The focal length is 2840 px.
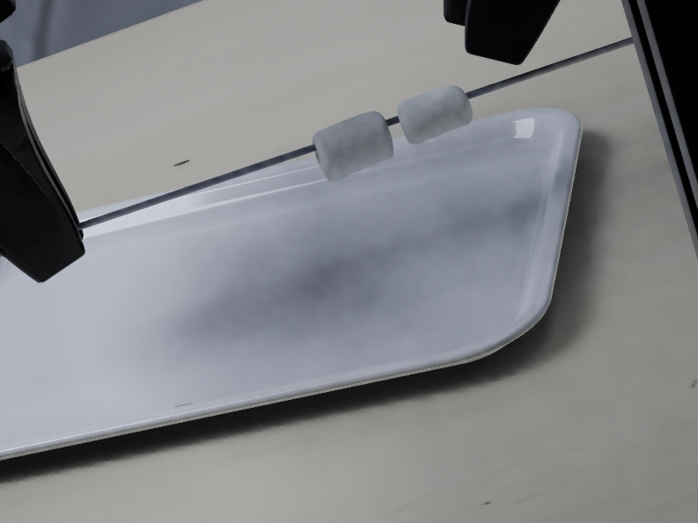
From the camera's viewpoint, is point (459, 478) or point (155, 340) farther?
point (155, 340)

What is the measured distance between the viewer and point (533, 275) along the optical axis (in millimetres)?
959

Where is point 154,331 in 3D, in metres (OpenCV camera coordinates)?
(-0.071, 0.026, 1.033)

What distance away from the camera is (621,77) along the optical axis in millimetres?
1122

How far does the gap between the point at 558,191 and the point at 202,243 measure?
0.16 meters

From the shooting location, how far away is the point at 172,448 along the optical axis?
957 mm

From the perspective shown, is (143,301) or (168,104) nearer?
(143,301)

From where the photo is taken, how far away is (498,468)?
2.869ft

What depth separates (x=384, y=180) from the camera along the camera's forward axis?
109.3 cm

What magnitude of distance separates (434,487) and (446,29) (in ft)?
1.30

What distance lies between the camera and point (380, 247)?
1036 mm

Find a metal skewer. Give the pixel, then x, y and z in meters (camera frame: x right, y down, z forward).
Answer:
(99, 219), at (-0.087, -0.015, 0.994)

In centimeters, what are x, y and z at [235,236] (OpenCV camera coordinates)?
(-4.3, -0.9, 108.9)

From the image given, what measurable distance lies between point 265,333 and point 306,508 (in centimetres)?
12.4

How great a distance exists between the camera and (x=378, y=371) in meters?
0.93

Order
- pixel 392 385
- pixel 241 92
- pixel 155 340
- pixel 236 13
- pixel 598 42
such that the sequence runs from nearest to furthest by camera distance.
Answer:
pixel 392 385 → pixel 155 340 → pixel 598 42 → pixel 241 92 → pixel 236 13

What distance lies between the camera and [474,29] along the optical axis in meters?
0.97

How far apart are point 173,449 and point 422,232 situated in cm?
13.9
